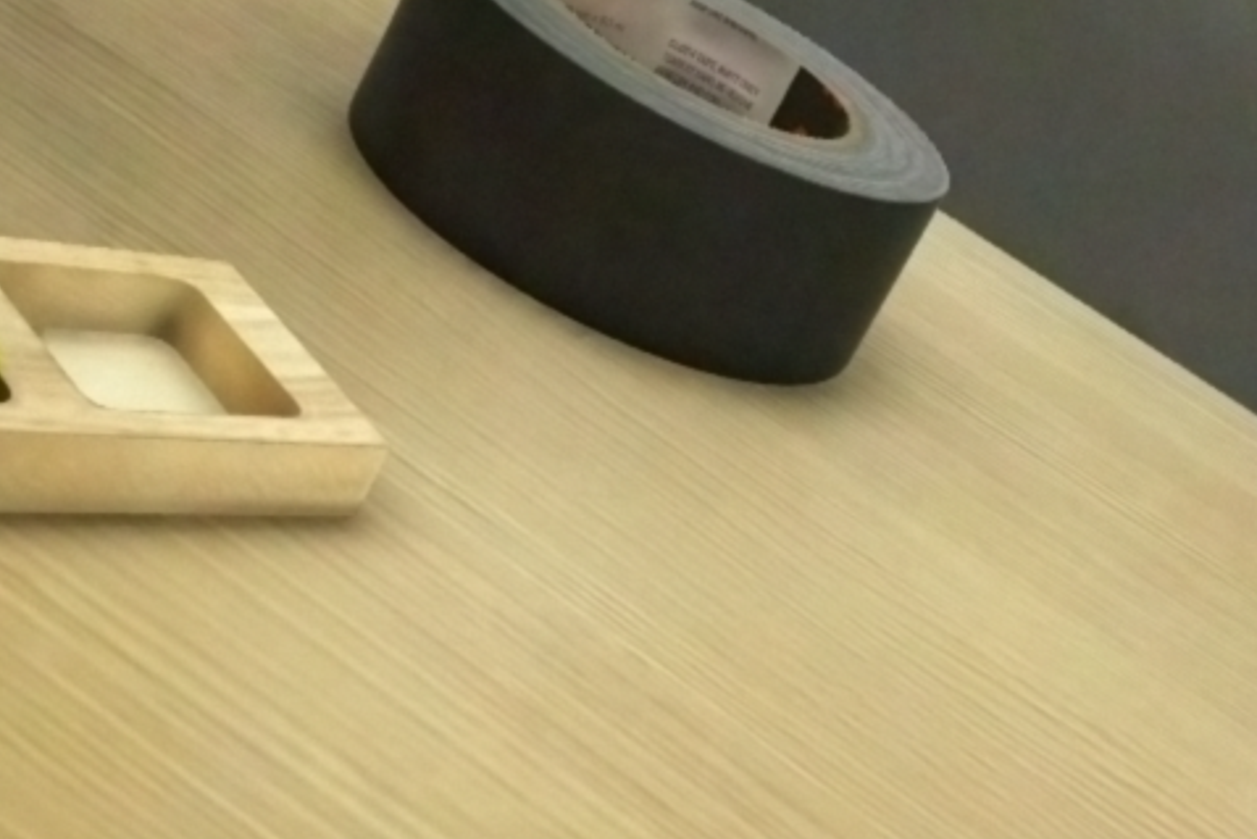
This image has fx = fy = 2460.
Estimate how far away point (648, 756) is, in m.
0.37
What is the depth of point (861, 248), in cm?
52.0
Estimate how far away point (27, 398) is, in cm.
34.3
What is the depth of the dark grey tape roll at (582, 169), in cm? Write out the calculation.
True size: about 12.1 cm
Edges: (389, 24), (897, 278)
Size in pixels = sqrt((897 - 389)^2 + (278 - 24)^2) = 568 px
Distance from the camera = focal length * true size / size in pixels = 2460 * 12.1 / 568 = 52.4 cm
